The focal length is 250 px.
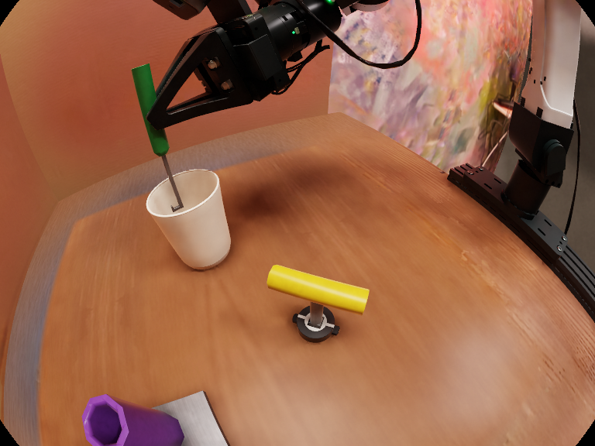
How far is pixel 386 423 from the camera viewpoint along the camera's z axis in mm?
131

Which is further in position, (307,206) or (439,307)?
(307,206)

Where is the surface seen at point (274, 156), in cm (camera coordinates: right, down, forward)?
(-4.0, -11.7, 42.2)

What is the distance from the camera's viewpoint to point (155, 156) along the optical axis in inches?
18.21

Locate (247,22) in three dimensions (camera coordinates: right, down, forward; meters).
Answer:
(-0.032, -0.130, 0.120)

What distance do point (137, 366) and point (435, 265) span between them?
31.4 centimetres

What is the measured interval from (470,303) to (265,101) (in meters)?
0.53

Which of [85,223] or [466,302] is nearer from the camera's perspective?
[466,302]

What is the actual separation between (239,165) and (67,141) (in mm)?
394

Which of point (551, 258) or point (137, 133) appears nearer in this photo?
point (551, 258)

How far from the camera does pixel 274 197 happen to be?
33.4cm

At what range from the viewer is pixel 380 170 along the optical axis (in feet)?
1.23

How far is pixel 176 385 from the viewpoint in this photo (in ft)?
0.51

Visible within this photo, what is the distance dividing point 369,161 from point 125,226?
0.41m

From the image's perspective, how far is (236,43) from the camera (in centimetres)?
16.0

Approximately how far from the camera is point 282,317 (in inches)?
8.11

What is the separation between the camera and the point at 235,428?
134mm
